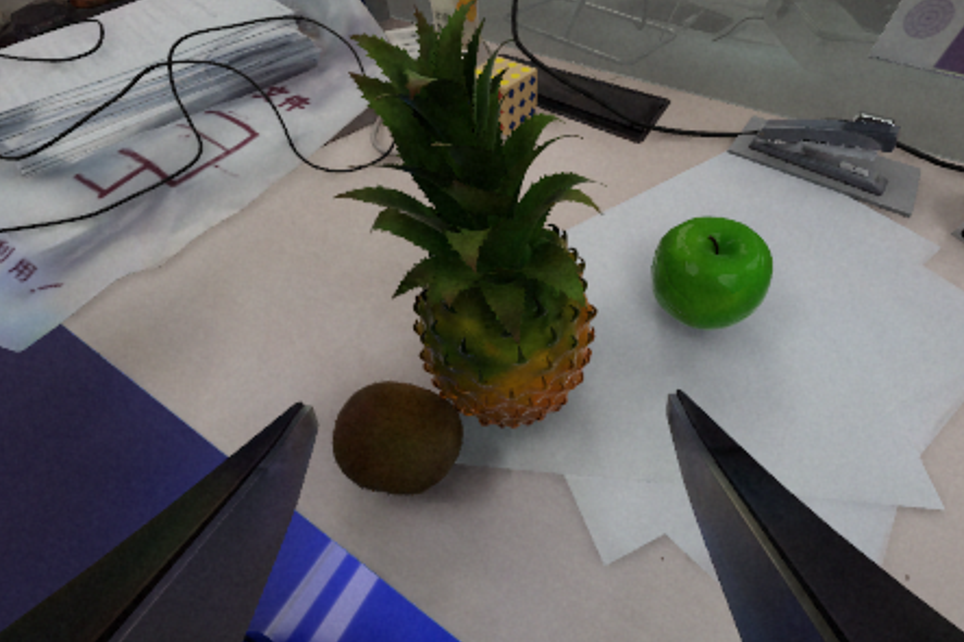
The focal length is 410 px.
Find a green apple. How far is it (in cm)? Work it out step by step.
Position in the image: (708, 266)
Opposite edges: (697, 328), (725, 217)
Span in pixels = √((725 − 697)² + (328 − 217)²) = 114 px
True span ≈ 7.9 cm
Depth = focal length × true span / span in pixels = 410 × 7.9 / 114 = 28.4 cm
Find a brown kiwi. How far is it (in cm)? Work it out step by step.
Position in the image: (368, 442)
Opposite edges: (337, 417), (455, 461)
Span in pixels = √((455 − 337)² + (461 − 417)²) = 126 px
True span ≈ 6.7 cm
Depth = focal length × true span / span in pixels = 410 × 6.7 / 126 = 21.8 cm
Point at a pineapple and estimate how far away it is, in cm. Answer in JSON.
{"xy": [527, 357], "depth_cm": 18.3}
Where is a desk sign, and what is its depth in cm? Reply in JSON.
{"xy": [958, 18], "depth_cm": 38.2}
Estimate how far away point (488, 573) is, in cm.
21.9
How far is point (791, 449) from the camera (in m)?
0.260
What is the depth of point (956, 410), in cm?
27.8
